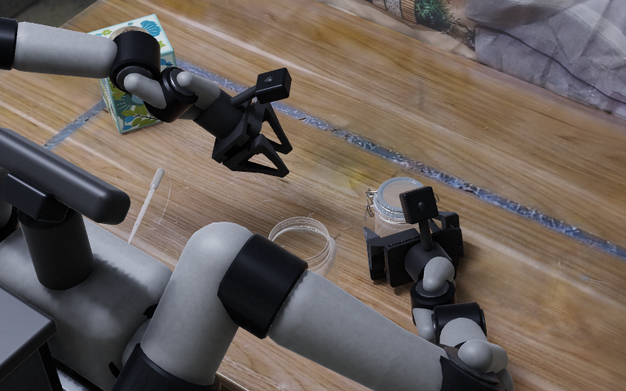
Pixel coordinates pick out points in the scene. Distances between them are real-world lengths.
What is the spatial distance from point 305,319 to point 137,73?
494mm

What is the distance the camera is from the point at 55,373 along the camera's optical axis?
1185 mm

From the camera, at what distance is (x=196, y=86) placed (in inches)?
58.45

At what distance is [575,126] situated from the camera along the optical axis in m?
1.82

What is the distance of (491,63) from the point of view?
1.93 metres

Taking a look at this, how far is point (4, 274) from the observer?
121.3 cm

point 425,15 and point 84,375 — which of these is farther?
point 425,15

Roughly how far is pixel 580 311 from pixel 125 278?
667 millimetres

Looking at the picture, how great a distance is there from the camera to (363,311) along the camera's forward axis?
1.12m

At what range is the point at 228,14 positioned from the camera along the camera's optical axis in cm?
207.9

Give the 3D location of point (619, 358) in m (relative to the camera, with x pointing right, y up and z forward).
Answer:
(0.395, -0.210, 1.495)

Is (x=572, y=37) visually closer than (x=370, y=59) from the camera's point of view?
Yes

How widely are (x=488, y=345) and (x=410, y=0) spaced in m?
0.91

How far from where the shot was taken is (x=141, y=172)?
70.61 inches

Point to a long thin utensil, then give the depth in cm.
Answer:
(158, 178), 176.5 cm

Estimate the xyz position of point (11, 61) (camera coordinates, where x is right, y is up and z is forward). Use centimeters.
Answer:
(-36.9, 16.4, 142.3)

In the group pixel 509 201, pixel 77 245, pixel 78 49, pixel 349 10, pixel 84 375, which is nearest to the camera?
pixel 77 245

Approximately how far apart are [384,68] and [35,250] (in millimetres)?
933
